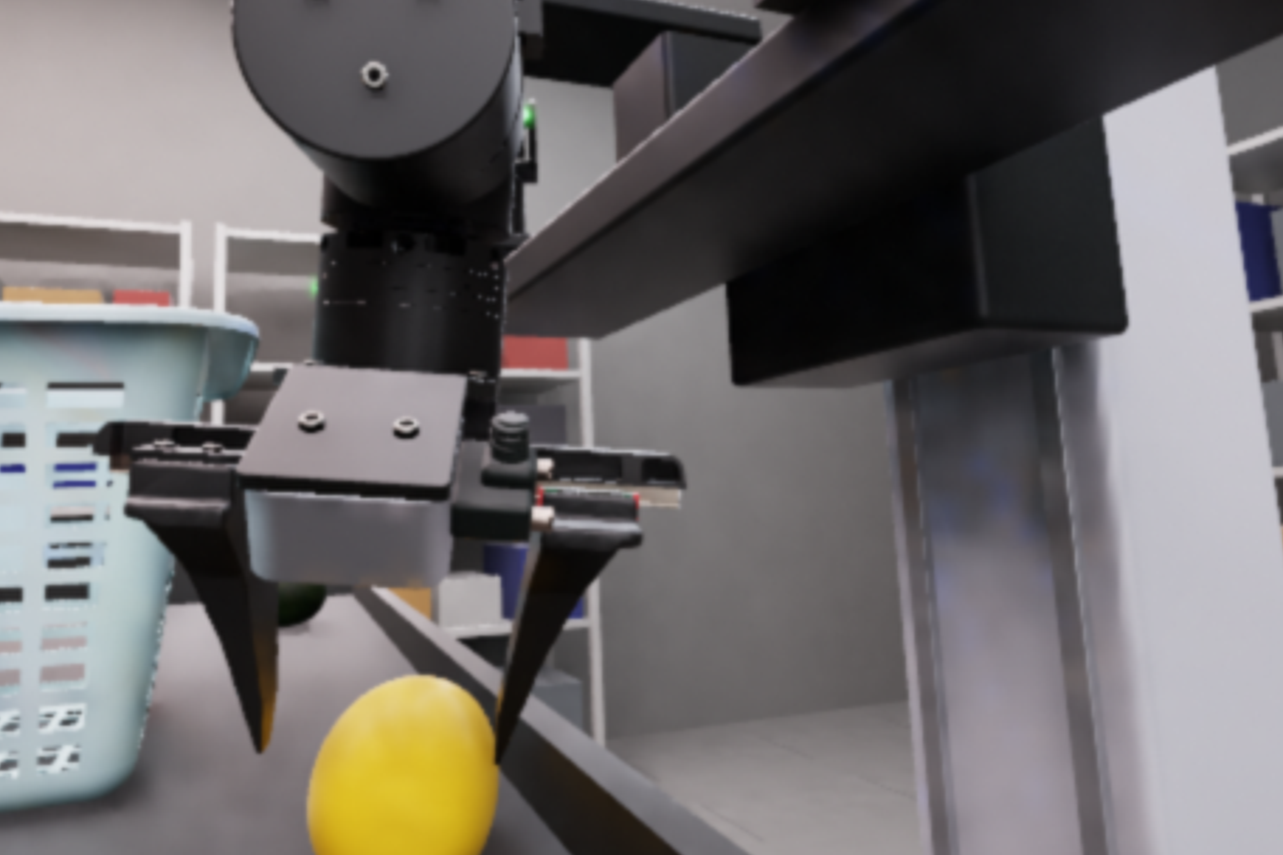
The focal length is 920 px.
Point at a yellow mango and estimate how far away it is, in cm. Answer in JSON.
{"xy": [412, 732], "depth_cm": 25.2}
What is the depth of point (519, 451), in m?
0.19
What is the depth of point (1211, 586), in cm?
48.6
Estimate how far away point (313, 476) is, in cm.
17.9
